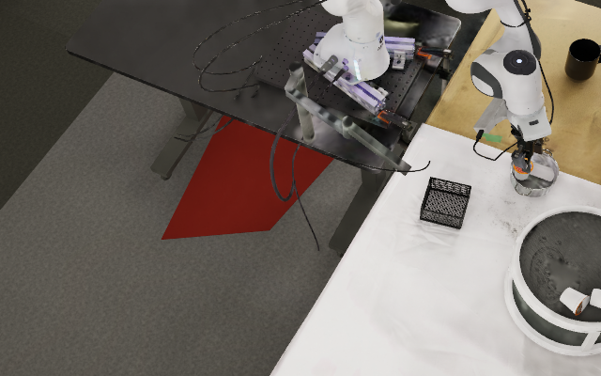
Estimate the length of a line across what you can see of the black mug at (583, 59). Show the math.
True size: about 11.9 cm
Endpoints: (578, 82), (588, 39)
Size in pixels = sqrt((588 - 578)^2 + (82 - 39)^2) = 44 px
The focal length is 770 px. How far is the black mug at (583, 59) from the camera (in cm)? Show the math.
Distance from the camera = focal length * true size / size in pixels = 770 * 11.9 / 44 = 208.2 cm
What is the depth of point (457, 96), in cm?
219.6
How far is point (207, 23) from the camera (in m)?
2.440
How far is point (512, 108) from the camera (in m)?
1.768
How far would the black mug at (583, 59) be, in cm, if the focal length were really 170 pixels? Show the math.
Distance from the camera = focal length * true size / size in pixels = 170 * 11.9 / 44 = 46.0 cm
